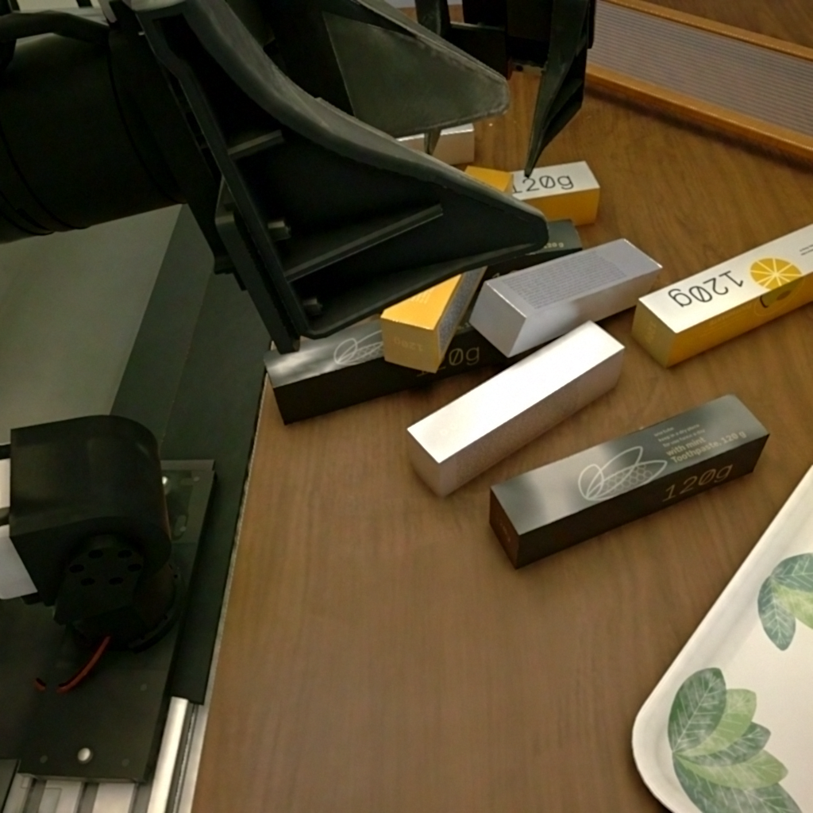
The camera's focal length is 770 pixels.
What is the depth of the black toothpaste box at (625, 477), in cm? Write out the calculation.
Physical span ~ 18.6 cm
Edge pixels: (493, 532), (759, 422)
Span in the image = sqrt((759 - 493)**2 + (532 - 422)**2) = 288 px
Depth = focal length * physical span / span in the image = 770 * 18.6 / 288 = 49.7 cm
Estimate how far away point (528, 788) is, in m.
0.408
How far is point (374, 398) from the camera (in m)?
0.587
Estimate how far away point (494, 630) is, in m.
0.465
